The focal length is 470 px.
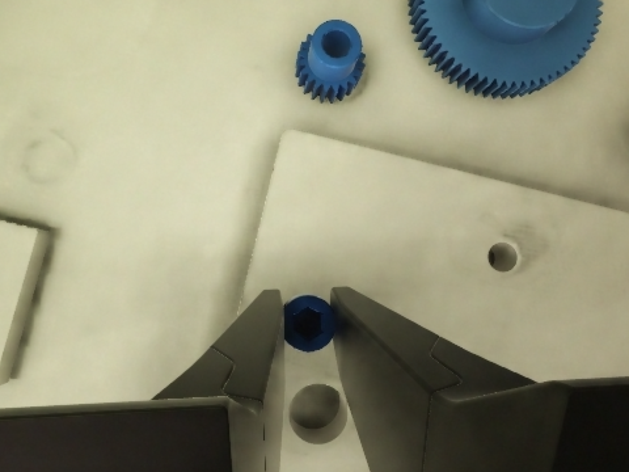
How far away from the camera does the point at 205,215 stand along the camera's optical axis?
0.152m

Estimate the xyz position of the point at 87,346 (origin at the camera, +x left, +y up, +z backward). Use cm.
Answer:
(7.3, -3.5, -14.4)

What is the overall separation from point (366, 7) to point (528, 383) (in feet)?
0.464

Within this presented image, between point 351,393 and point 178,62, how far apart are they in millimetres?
121

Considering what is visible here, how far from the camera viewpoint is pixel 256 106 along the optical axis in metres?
0.157

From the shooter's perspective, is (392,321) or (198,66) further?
(198,66)

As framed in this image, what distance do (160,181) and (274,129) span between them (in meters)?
0.042

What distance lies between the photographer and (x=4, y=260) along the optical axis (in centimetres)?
13.5

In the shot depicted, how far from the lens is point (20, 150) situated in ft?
0.481

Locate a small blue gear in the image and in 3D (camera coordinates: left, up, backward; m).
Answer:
(324, 66), at (-0.003, 0.051, -0.140)

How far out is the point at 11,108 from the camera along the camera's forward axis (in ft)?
0.483

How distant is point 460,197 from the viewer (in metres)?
0.148

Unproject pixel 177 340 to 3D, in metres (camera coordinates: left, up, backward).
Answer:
(0.044, -0.034, -0.148)

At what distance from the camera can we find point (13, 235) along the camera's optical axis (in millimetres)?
136

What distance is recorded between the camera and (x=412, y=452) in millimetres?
68

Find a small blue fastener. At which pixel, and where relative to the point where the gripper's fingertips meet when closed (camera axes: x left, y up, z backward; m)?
(299, 327), offset (0.000, -0.004, 0.003)

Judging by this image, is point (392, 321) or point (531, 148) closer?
point (392, 321)
